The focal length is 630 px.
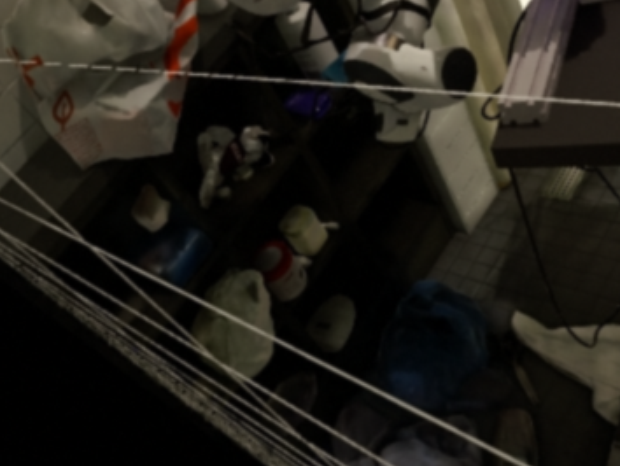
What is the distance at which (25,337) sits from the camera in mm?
2434

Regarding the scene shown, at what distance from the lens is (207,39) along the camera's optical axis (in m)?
1.022

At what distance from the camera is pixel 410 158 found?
1531 millimetres

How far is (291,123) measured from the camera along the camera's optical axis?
1.205 metres

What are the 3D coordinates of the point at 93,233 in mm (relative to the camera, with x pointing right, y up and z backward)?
(-414, -2, -1171)

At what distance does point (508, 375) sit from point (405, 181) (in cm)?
52.6

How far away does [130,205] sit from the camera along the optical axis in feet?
3.986

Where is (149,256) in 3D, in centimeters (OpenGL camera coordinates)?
(-29.3, -4.3, -112.9)

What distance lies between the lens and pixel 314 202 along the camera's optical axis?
140.5cm

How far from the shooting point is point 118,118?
33.74 inches

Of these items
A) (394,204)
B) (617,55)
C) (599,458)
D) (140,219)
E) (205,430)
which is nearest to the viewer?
(617,55)

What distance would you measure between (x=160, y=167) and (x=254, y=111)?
274 millimetres

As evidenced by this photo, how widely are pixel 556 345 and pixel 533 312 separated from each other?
10.8 cm

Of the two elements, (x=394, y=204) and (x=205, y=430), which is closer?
(x=205, y=430)

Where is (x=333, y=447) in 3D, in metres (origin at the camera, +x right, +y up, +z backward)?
(0.052, -0.492, -1.461)

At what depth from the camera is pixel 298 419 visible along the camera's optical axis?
1.405 metres

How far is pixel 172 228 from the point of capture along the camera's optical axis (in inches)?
45.27

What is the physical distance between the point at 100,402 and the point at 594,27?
72.66 inches

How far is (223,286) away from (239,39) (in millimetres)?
447

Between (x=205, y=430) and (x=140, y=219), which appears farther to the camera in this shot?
(x=205, y=430)

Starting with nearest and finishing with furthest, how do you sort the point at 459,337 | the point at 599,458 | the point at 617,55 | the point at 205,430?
the point at 617,55 → the point at 599,458 → the point at 459,337 → the point at 205,430

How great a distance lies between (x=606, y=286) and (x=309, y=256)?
2.197 ft
